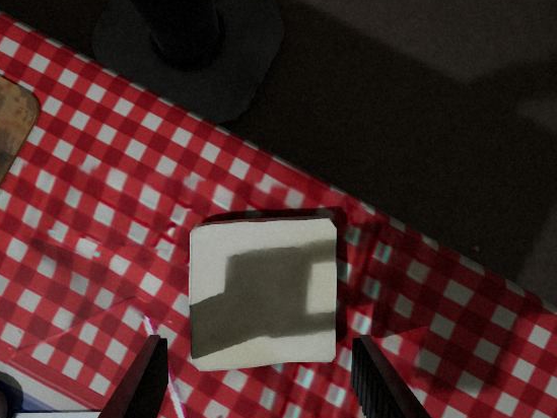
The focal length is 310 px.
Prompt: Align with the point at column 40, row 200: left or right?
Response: left

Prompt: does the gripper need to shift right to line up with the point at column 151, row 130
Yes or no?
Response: no

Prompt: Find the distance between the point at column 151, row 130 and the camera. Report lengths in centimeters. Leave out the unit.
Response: 15.3

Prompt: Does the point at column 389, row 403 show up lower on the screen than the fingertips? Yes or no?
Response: yes

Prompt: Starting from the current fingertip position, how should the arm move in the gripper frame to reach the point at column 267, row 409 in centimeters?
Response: right: 0.4; down: 3.9; forward: 0.5

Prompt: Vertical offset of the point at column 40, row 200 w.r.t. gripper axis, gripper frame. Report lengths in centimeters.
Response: up: 6.0

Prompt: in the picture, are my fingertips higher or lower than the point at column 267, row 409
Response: higher

